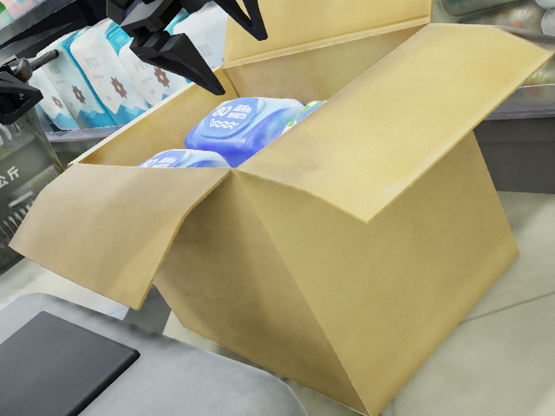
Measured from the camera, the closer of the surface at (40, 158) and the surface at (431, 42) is the surface at (431, 42).
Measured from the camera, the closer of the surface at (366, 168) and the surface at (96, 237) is the surface at (366, 168).
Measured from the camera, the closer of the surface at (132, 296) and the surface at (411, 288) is the surface at (132, 296).
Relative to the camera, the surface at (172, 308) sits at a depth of 89.1 centimetres.
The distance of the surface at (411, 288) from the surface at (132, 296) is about 27.2 centimetres.
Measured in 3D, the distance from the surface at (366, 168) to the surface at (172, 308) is 52.6 centimetres.
